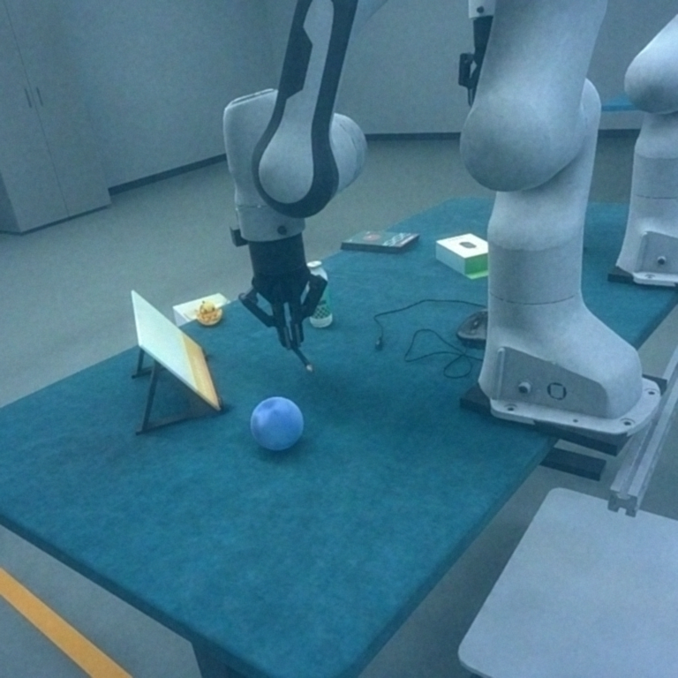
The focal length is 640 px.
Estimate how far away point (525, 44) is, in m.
0.630
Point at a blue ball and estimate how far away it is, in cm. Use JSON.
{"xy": [287, 423], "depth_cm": 78.1}
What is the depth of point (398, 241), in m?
1.478
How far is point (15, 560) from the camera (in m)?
1.783
